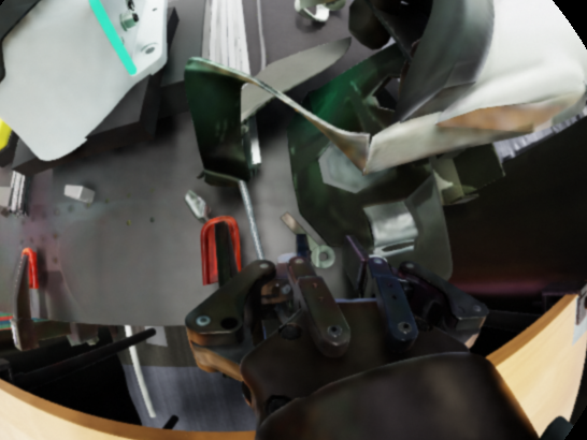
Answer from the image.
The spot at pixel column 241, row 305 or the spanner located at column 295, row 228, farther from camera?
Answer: It's the spanner located at column 295, row 228.
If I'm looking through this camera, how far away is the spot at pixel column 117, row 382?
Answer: Roughly 62.9cm from the viewpoint.
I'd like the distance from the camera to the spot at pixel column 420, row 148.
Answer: That's 10.8cm.
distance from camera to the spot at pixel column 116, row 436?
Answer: That's 11.9cm.
